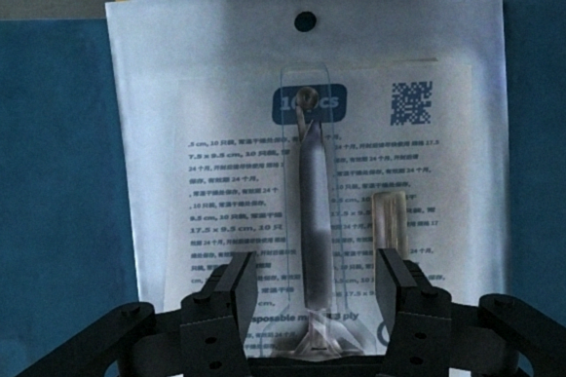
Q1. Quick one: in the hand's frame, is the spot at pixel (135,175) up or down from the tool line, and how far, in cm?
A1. Up by 3.4 cm.

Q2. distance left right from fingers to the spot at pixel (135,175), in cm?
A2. Left by 8.0 cm.

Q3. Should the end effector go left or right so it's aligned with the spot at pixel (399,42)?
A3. Right.

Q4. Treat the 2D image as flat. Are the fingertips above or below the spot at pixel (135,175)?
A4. Below.

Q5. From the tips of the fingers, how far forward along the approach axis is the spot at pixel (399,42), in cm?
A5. 4.4 cm.

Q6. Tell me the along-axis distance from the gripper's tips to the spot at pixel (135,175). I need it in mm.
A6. 33 mm.

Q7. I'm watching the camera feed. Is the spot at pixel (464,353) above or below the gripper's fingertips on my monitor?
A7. Below.

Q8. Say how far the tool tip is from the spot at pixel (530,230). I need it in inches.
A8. 3.9 in.

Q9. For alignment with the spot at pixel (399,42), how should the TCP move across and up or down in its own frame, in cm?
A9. Right by 3.6 cm; up by 8.9 cm.

